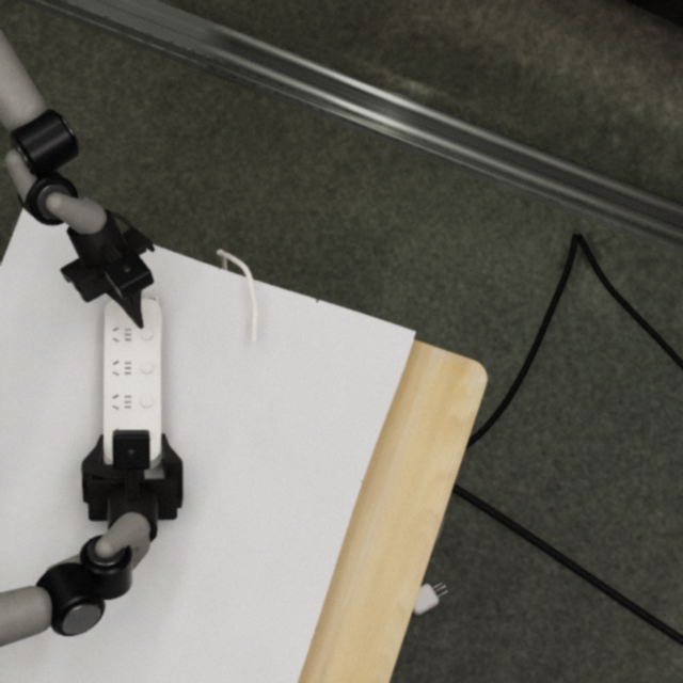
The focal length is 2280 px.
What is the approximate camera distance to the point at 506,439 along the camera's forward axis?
3419 mm

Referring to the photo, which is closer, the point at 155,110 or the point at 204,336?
the point at 204,336

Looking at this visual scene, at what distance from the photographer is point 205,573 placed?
2.656 m

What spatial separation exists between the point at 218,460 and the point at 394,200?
0.931m

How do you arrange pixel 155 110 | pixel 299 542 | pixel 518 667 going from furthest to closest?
pixel 155 110 > pixel 518 667 > pixel 299 542

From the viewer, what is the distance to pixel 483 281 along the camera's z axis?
3.497m

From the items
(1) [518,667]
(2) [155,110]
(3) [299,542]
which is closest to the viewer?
(3) [299,542]

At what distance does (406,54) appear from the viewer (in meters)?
3.609

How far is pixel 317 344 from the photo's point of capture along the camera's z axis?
275.6cm

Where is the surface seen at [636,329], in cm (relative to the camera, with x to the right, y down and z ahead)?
(45.2, -1.9, 349.2)

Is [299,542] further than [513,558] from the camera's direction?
No

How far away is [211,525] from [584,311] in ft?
3.306

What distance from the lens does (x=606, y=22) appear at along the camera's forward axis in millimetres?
3656

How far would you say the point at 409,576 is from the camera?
269.3 centimetres

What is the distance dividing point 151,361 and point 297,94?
923 mm

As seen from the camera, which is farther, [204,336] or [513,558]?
[513,558]

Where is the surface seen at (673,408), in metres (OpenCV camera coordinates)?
(0.503, 0.101, 3.456)

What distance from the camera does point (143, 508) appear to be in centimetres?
257.9

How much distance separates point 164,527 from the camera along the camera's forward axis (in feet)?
8.760

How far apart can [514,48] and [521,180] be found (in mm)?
254

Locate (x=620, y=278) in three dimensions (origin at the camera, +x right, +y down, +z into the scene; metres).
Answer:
(0.430, -0.098, 3.517)

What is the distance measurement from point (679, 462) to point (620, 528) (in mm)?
140

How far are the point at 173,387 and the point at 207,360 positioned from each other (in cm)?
5.4
